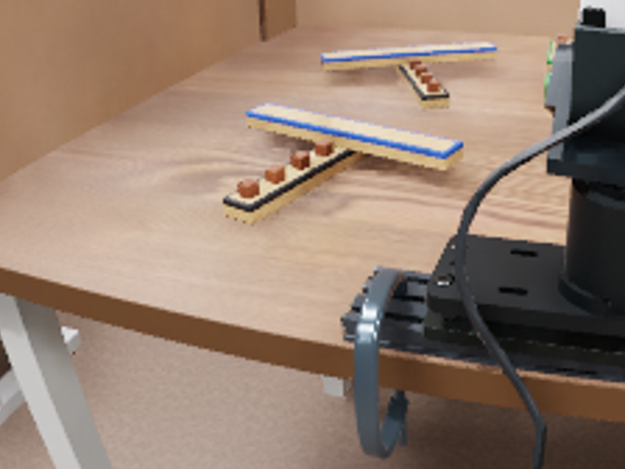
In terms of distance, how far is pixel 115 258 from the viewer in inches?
20.32

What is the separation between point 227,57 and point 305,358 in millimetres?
693

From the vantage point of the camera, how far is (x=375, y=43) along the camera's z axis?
1.04 meters

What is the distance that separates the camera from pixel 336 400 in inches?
56.76

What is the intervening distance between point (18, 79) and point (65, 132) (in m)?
0.09

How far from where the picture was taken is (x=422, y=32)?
1090mm

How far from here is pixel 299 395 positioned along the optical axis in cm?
146.8

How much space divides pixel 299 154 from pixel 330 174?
3.4 cm

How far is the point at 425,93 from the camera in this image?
0.75 m

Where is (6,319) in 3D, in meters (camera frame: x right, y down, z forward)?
(-0.285, 0.081, 0.618)

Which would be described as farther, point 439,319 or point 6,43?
point 6,43

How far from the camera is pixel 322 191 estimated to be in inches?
23.22

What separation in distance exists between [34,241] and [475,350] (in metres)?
0.36

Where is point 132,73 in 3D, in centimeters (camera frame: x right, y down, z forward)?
(-22.2, -18.8, 82.8)

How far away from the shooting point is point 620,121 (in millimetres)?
301
